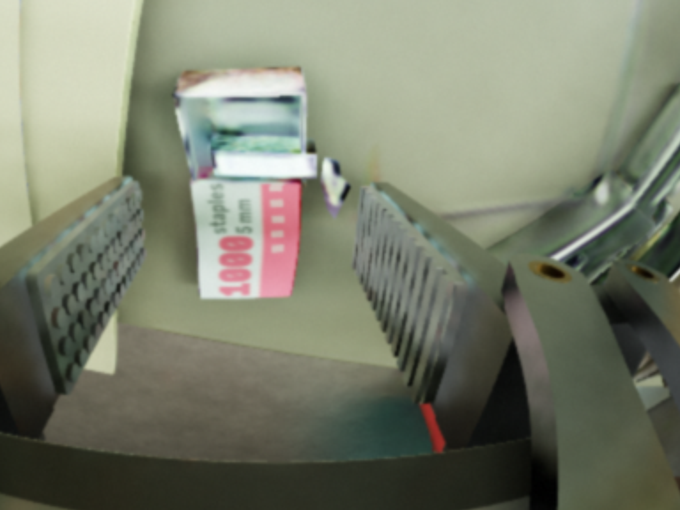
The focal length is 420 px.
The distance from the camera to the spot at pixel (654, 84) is 111 millimetres.
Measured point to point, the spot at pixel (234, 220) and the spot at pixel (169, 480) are 103 millimetres apart.
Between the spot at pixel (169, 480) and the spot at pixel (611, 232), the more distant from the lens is the spot at pixel (611, 232).
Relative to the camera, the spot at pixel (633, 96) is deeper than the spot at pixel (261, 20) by 27 millimetres.
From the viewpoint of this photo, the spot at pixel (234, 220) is 119 millimetres away.
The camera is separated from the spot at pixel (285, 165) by 105 millimetres.
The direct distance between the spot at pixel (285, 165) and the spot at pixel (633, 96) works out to 123 millimetres.
